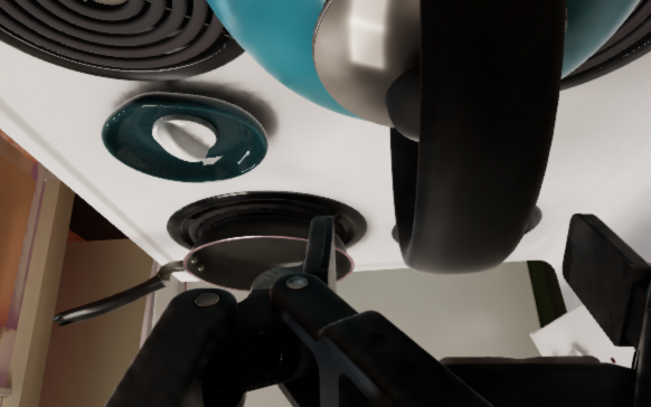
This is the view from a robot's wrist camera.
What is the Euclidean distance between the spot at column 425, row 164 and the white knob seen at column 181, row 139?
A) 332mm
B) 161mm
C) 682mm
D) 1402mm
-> A
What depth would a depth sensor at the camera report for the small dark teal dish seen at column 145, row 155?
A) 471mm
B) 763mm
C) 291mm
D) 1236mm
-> A
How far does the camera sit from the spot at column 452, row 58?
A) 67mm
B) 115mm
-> B
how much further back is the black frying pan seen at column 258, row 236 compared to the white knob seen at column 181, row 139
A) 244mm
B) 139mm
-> B
